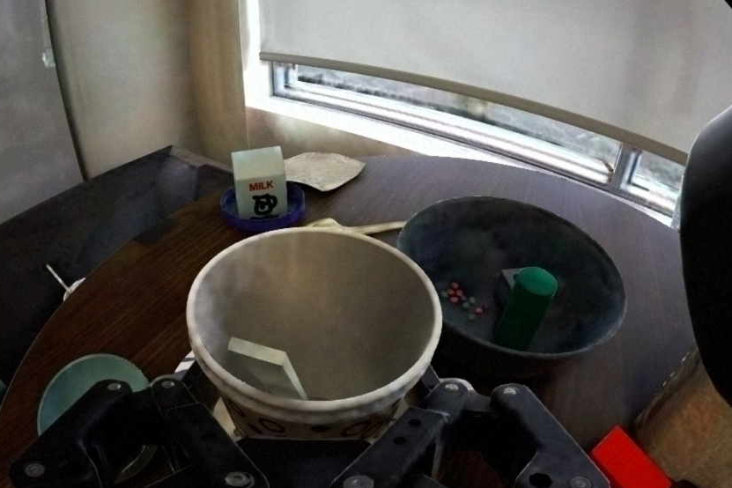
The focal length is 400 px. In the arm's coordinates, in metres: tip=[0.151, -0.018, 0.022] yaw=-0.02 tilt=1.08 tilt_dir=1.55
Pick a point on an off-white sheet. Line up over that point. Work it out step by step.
Off-white sheet: at (314, 165)
Going straight down, the gripper lands at: (315, 414)
Offset right in the image ~ -0.008 m
Offset up in the image ~ 0.373 m
Image right, in the arm's axes = (cos(yaw), sin(yaw)) = (cos(-0.02), sin(-0.02)) = (1.000, -0.020)
Image up, in the arm's axes = (-sin(yaw), cos(yaw)) = (0.020, 1.000)
Move = offset right * image right + offset up * image up = -0.008 * (1.000, -0.020) + 0.373 * (0.020, 1.000) = (-0.001, 0.373) m
Goal = tip + move = (0.151, -0.018) + (-0.001, 0.373) = (0.150, 0.355) m
Distance to move = sqrt((-0.001)**2 + 0.373**2) = 0.373 m
Already lined up (within 0.02 m)? 0.373 >= 0.02, so no
